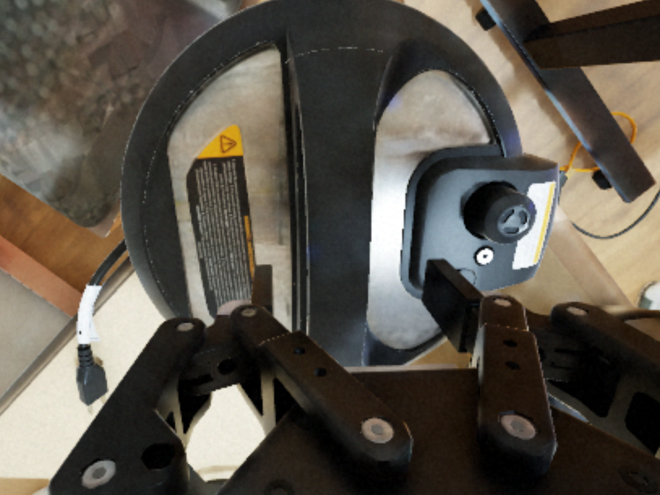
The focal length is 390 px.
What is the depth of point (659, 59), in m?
0.60
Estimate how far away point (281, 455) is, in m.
0.07
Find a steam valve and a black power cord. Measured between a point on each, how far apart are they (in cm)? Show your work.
Steam valve: at (501, 221), depth ≈ 19.9 cm
Black power cord: at (93, 374), depth ≈ 30.8 cm
Difference across the image ≈ 28.7 cm
Depth difference = 30.8 − 19.9 = 10.9 cm
Straight-line distance = √(difference across the image² + depth difference²) = √(28.7² + 10.9²) = 30.7 cm
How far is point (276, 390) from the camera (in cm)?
9.5
